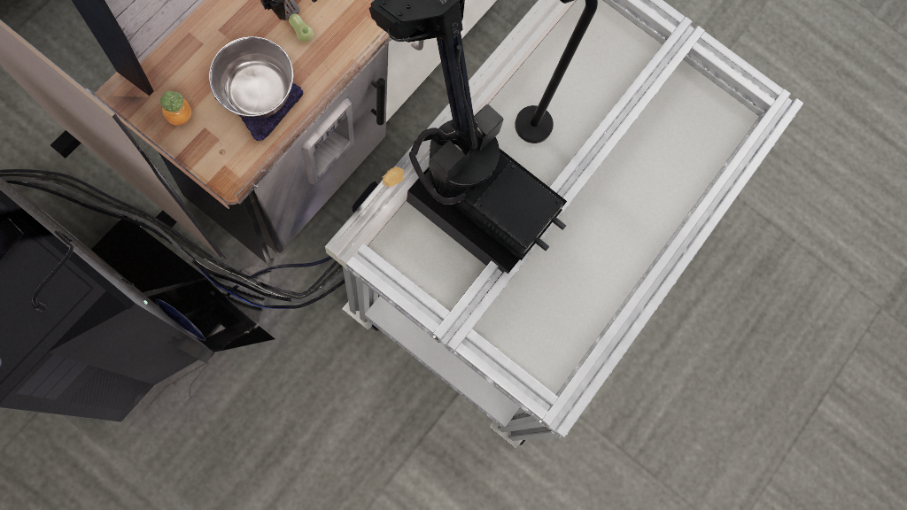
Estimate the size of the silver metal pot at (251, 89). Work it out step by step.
True size ≈ 11.4 cm
Edge pixels: (211, 63), (290, 89)
Size in the image = √((290 - 211)² + (89 - 63)²) = 83 px
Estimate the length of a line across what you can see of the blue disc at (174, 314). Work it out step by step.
True size ≈ 10.4 cm
Edge pixels: (155, 299), (204, 339)
Size in the image = √((204 - 155)² + (339 - 299)²) = 63 px
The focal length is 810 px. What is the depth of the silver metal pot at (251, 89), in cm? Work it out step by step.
Distance from the camera = focal length · true size / size in the image = 810 · 11.4 / 83 = 111.3 cm
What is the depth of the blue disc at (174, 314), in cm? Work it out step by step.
Distance from the camera = focal length · true size / size in the image = 810 · 10.4 / 63 = 133.7 cm
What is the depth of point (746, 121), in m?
1.314
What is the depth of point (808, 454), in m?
1.677
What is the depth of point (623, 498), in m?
1.620
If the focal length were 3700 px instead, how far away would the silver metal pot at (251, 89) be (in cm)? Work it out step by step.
Distance from the camera = focal length · true size / size in the image = 3700 · 11.4 / 83 = 508.2 cm
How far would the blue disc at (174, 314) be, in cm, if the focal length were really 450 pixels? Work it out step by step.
Distance from the camera = focal length · true size / size in the image = 450 · 10.4 / 63 = 74.3 cm
